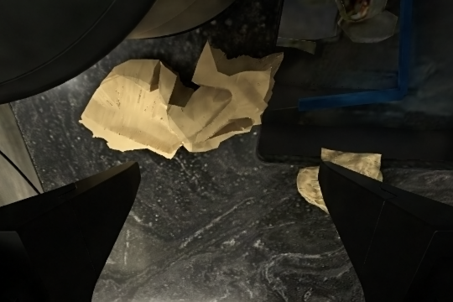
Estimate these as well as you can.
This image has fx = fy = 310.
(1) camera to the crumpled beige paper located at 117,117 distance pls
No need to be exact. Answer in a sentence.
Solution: Its depth is about 22 cm.
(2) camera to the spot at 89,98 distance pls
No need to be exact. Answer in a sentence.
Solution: Its depth is about 22 cm.
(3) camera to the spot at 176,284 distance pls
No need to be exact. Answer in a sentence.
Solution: Its depth is about 38 cm.
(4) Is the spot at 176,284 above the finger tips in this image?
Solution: Nope.
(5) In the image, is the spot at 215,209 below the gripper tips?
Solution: Yep.
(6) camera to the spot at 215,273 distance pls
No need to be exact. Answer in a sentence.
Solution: Its depth is about 37 cm.
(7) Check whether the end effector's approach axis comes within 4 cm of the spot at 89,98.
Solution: nope
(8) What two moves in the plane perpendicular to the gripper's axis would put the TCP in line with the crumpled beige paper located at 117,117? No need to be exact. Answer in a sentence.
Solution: The in-plane displacement from the gripper axis to the crumpled beige paper located at 117,117 amounts to 8 cm to the left and 1 cm down.
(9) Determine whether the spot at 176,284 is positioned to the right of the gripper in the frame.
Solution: nope
